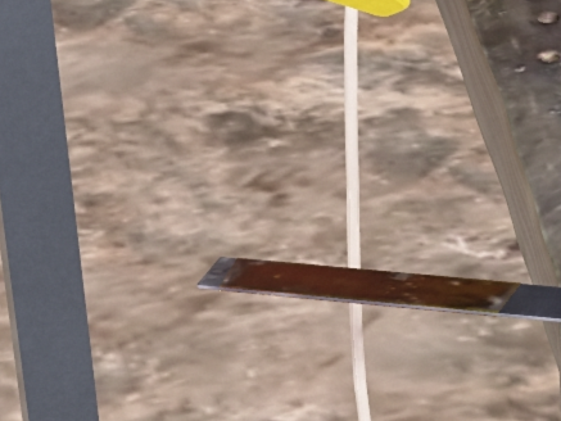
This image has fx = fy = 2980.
**Out of the spot at pixel (36, 290) and the spot at pixel (524, 23), which is closer in?**
the spot at pixel (524, 23)

**Please tell me the depth of the spot at pixel (429, 293) as seen from the camera.**
4.1 ft

**Find the distance between the spot at pixel (546, 50) and the camera.**
4.8 ft

**Say the depth of the spot at pixel (352, 98).**
5.5 ft

**The spot at pixel (358, 398) and the spot at pixel (352, 98): distance?**
0.7 ft

**Can you tell how far the spot at pixel (358, 398) is from the camera?**
5.8 ft

**Estimate the distance that separates the spot at pixel (429, 293) and the spot at pixel (40, 226).**
1.7 ft

**Could you estimate how far the spot at pixel (40, 226) is from the camera?**
5.7 ft

